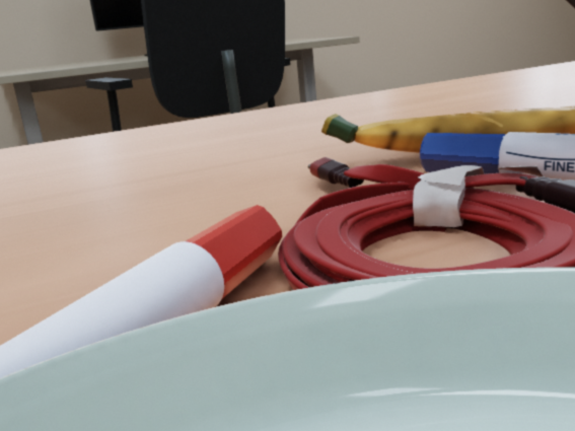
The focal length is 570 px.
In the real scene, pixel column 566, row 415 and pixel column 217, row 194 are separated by 18 centimetres, point to point.
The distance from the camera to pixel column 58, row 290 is 16 centimetres.
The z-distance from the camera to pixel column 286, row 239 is 16 centimetres.
